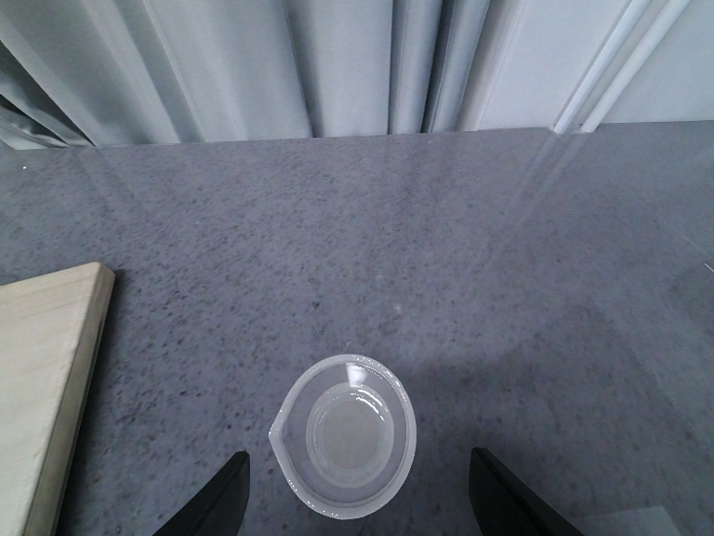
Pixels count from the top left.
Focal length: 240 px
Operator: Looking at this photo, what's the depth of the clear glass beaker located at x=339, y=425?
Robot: That's 119 mm.
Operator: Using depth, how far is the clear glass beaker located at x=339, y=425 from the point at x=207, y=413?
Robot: roughly 82 mm
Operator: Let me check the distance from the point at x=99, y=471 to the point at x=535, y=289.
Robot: Somewhere around 295 mm.
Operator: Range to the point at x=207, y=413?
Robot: That's 141 mm.
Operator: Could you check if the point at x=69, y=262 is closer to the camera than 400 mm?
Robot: Yep.
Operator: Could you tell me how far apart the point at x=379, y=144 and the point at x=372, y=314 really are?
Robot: Around 253 mm.
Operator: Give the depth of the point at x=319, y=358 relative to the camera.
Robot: Depth: 160 mm.
